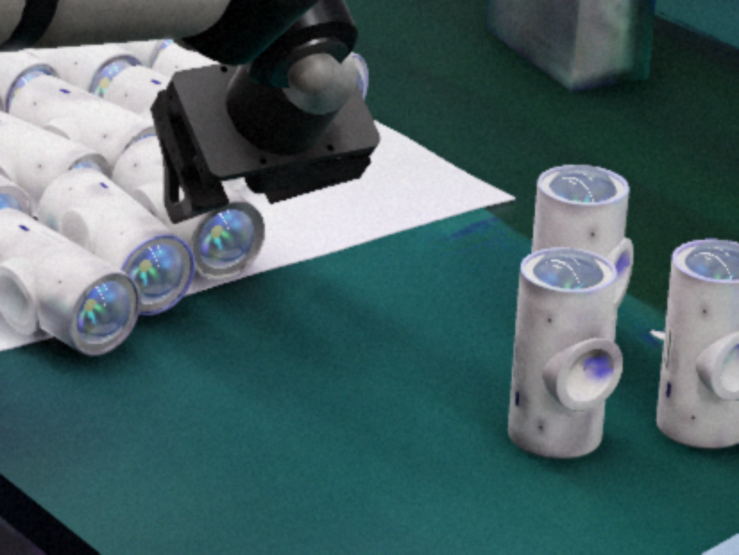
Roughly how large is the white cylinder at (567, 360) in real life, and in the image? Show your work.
Physical size ~ 10.8 cm
Edge pixels: (560, 458), (576, 248)
Size in pixels = sqrt((576 - 560)**2 + (458 - 248)**2) = 211 px
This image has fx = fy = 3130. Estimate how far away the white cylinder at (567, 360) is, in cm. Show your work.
Depth = focal length * physical size / size in pixels = 3130 * 10.8 / 211 = 160.2 cm
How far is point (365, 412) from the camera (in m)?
1.61
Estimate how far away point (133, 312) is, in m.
1.66
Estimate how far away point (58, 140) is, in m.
1.78
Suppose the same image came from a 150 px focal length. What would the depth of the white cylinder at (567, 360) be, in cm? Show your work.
Depth = focal length * physical size / size in pixels = 150 * 10.8 / 211 = 7.7 cm
